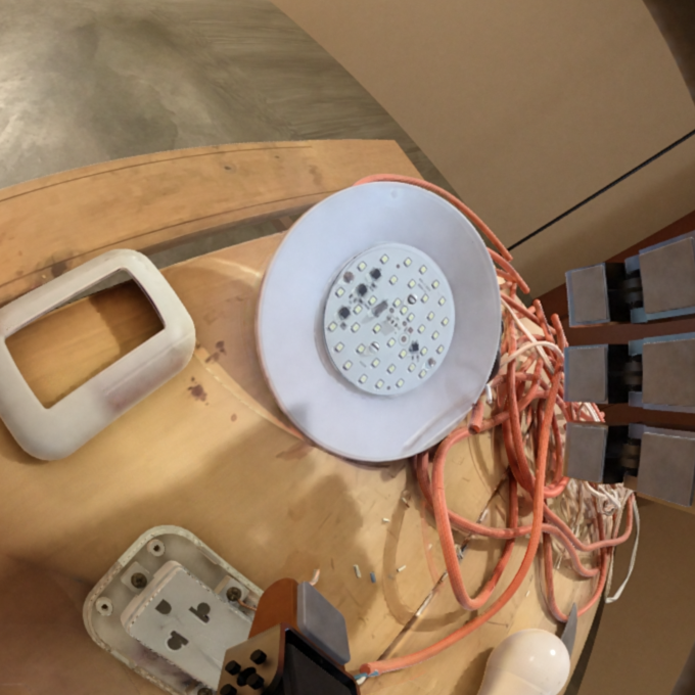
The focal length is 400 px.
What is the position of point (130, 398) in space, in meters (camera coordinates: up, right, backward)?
(-0.021, -0.088, -0.146)

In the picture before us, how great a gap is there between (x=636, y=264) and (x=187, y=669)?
0.833ft

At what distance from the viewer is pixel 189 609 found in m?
0.126

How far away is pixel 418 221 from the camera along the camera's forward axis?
0.213 meters

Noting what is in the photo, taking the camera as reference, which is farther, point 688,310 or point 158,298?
point 158,298

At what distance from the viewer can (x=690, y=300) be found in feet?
0.373

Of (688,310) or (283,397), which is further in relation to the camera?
(283,397)

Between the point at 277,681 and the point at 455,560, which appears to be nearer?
the point at 277,681

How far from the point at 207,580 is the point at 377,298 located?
0.527 ft

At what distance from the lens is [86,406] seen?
129 millimetres

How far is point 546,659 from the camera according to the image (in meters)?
0.177

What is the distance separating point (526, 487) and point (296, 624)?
241mm

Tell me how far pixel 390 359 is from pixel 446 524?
0.097 m

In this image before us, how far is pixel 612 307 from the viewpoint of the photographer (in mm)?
162

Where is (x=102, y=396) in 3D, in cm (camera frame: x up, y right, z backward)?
(-1.9, -9.4, -13.5)

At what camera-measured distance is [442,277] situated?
0.228 m

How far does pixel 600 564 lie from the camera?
0.344 meters
